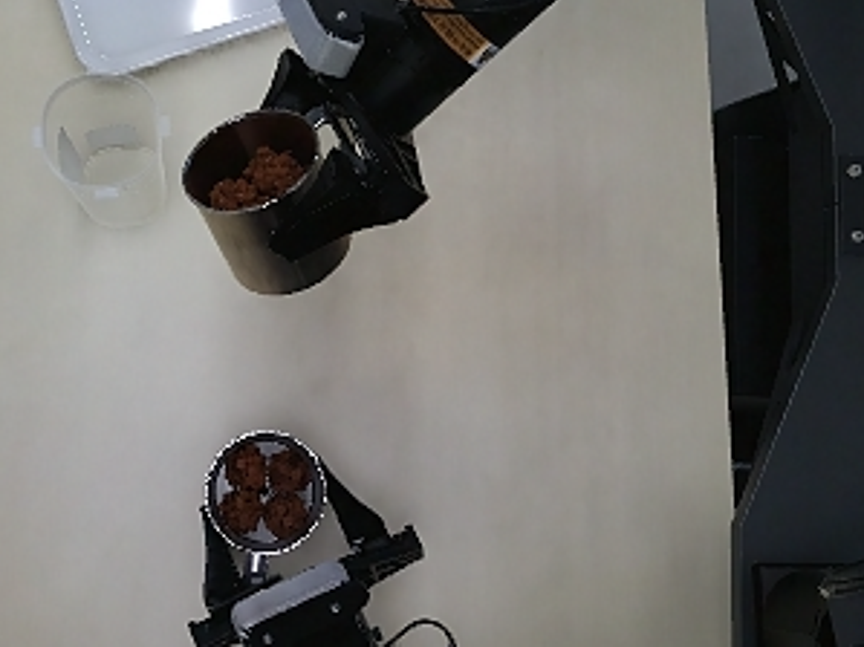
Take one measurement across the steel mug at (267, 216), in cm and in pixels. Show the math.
Physical size ≈ 11.0 cm
Opposite edges: (245, 112), (285, 294)
Size in the image = √((285 - 245)² + (294 - 112)²) = 186 px
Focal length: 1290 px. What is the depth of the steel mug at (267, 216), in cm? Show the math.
Depth = focal length × physical size / size in the image = 1290 × 11.0 / 186 = 76.3 cm
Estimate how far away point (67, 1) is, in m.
1.01
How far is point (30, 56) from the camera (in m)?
1.02
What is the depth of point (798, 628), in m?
0.84
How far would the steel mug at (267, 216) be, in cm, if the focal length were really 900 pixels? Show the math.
Depth = focal length × physical size / size in the image = 900 × 11.0 / 186 = 53.2 cm
